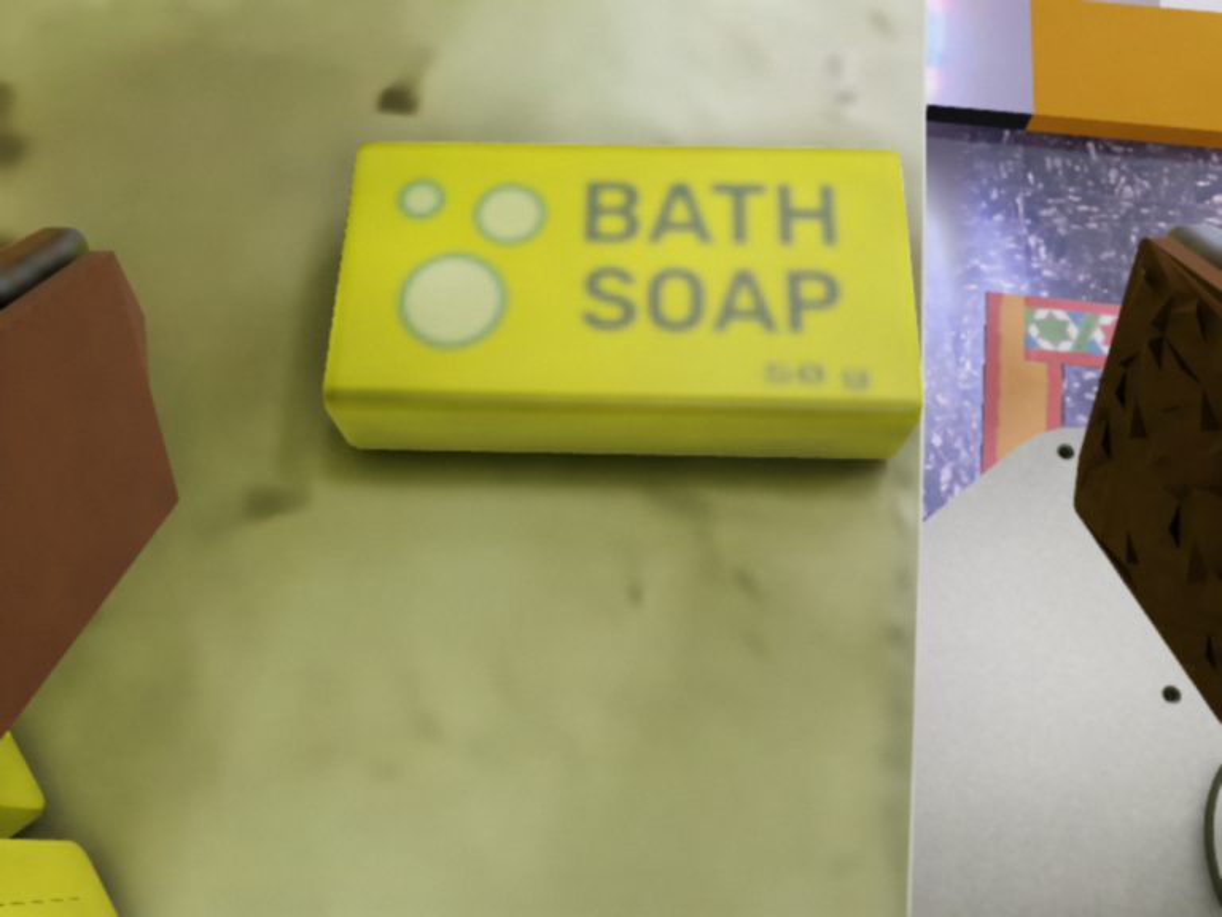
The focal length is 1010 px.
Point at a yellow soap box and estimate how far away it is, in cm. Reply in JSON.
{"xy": [799, 258], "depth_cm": 11.9}
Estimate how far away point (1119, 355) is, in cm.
8.2
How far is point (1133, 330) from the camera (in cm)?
8.1
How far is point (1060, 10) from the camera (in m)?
1.356
